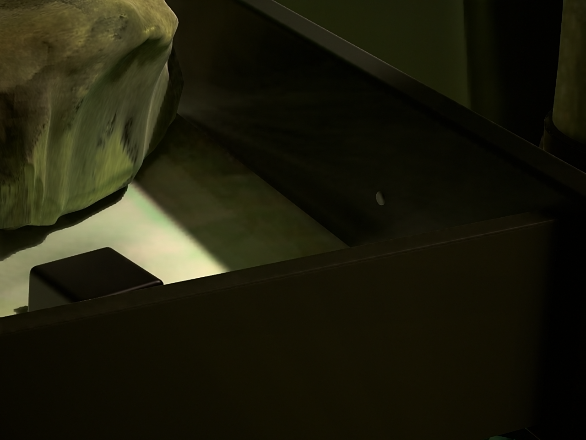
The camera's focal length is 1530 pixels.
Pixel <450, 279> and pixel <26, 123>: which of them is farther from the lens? pixel <26, 123>
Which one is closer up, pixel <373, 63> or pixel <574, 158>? pixel <373, 63>
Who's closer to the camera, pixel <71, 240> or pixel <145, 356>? pixel <145, 356>
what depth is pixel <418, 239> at 529 mm
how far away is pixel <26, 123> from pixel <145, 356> 215 mm
